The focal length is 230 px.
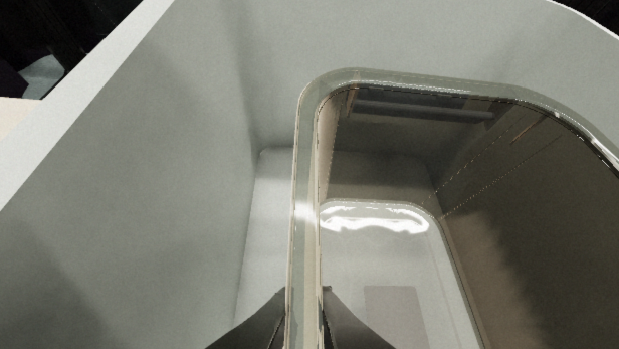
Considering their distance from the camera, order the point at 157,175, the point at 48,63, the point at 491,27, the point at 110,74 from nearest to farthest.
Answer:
the point at 110,74 → the point at 157,175 → the point at 491,27 → the point at 48,63

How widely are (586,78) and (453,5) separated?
10.2 centimetres

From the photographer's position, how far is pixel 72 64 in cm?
107.3

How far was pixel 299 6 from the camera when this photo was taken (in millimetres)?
172

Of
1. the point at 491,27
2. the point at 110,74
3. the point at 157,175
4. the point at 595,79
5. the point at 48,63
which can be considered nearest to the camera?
the point at 110,74

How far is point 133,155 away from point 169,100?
32 mm

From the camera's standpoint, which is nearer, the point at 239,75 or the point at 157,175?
the point at 157,175

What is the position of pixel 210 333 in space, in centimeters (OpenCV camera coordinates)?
(-6.0, 9.5, 13.7)

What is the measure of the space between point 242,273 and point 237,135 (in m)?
0.120

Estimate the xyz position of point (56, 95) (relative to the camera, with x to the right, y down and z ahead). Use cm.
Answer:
(-7.1, -2.2, 6.3)

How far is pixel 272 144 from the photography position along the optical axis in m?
0.281

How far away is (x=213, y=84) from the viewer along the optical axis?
0.141 meters

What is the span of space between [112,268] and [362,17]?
21.4cm

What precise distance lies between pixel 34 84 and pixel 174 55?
167.4 centimetres

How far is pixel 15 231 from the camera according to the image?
4.6 centimetres

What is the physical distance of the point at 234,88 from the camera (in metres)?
0.181

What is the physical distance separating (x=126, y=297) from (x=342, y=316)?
2.74 inches

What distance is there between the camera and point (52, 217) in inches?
2.06

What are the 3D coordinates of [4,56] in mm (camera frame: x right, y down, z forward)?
(-1453, -561, 1074)

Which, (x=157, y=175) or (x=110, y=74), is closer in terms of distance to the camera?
(x=110, y=74)

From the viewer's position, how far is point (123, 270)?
7.2cm

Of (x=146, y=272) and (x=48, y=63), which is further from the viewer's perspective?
(x=48, y=63)

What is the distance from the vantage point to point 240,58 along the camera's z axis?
188 mm
